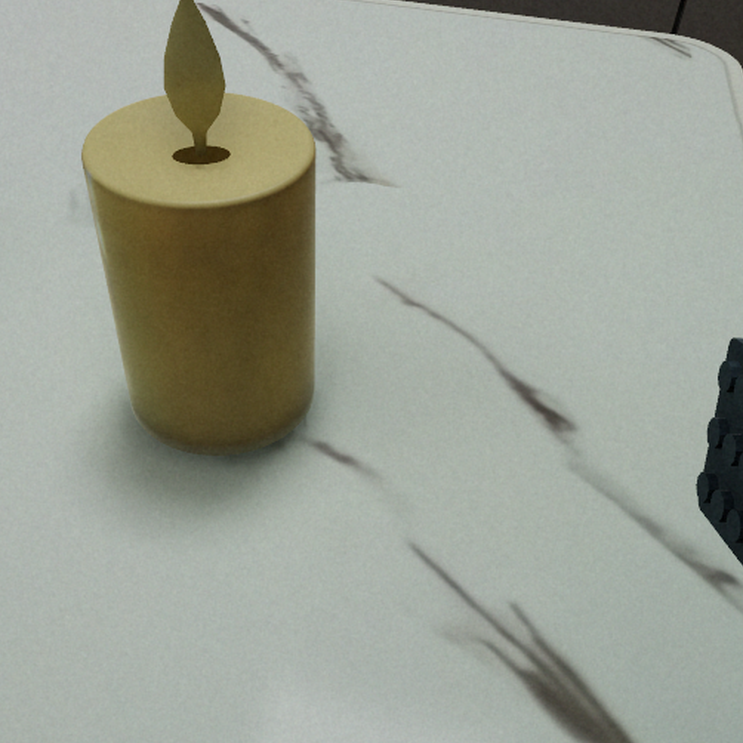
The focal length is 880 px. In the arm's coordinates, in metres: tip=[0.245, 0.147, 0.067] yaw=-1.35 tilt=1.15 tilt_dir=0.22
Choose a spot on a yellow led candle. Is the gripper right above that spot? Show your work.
Yellow led candle: at (157, 169)
Spot straight below the gripper: (325, 735)
Error right in the image: about -0.041 m
Error up in the image: about 0.088 m
Image right, in the arm's axes = (cos(yaw), sin(yaw)) = (cos(-1.35), sin(-1.35)) = (0.219, -0.976)
Image up, in the arm's axes = (-sin(yaw), cos(yaw)) = (0.976, 0.219)
Move = error right * image right + error up * image up = -0.041 * (0.219, -0.976) + 0.088 * (0.976, 0.219) = (0.077, 0.059) m
Target = tip + move = (0.245, 0.147) + (0.077, 0.059) = (0.322, 0.206) m
Distance to move = sqrt(0.077^2 + 0.059^2) = 0.097 m
Lined up (within 0.02 m)? 0.097 >= 0.02, so no
